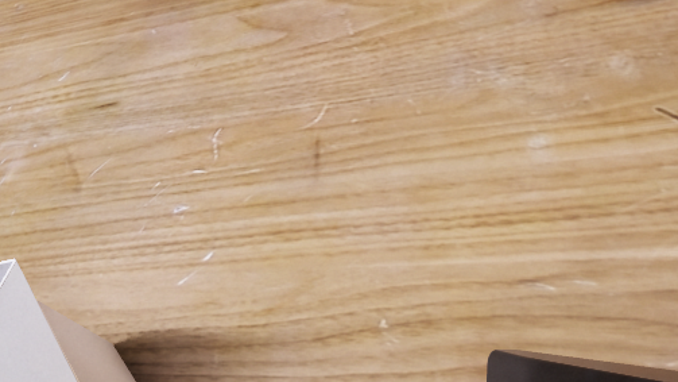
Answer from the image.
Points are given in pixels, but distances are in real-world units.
The spot at (383, 37) is how far from the spot at (0, 130)? Answer: 9.8 in
delta depth the spot at (0, 130) vs the spot at (516, 258)? Answer: 3.9 in
does the spot at (163, 278) sit closer to the lens than the spot at (383, 37) does
Yes or no? Answer: Yes
Tell me the distance from the viewpoint to the spot at (647, 181). Answer: 12.0 in
